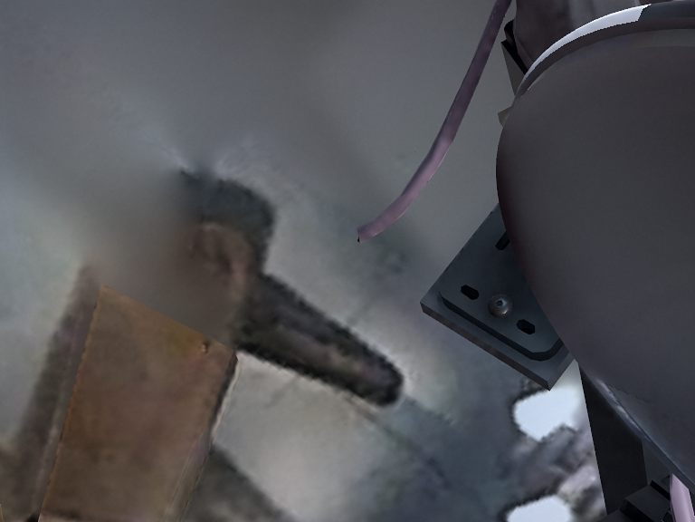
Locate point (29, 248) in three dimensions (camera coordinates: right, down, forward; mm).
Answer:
(-311, -12, 2006)

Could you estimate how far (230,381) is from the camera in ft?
6.171

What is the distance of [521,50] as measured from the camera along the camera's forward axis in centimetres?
91.3

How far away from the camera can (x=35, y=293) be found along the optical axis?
6.502 feet

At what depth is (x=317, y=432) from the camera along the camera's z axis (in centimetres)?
186.2

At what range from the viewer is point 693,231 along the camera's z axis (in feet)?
1.234

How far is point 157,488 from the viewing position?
5.971 ft

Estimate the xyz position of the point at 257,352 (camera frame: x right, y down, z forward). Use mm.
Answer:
(-84, 85, 1910)

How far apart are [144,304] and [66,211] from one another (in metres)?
0.137

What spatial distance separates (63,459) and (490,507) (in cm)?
38.6

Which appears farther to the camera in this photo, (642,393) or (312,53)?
(312,53)

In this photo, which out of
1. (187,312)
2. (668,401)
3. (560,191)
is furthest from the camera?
(187,312)

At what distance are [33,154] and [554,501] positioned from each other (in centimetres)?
64.4

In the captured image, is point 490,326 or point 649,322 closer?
point 649,322

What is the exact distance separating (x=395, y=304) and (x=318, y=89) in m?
0.256

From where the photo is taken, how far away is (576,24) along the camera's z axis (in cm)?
85.5

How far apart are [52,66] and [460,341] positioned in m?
0.536

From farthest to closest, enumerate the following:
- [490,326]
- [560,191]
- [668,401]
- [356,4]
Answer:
[356,4] → [490,326] → [668,401] → [560,191]

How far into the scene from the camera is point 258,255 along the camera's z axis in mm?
1957

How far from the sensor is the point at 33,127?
6.797ft

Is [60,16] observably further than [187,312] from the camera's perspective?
Yes

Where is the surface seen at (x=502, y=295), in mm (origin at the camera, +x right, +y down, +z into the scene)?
(77, 17, 1023)

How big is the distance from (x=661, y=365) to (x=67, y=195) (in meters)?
1.626
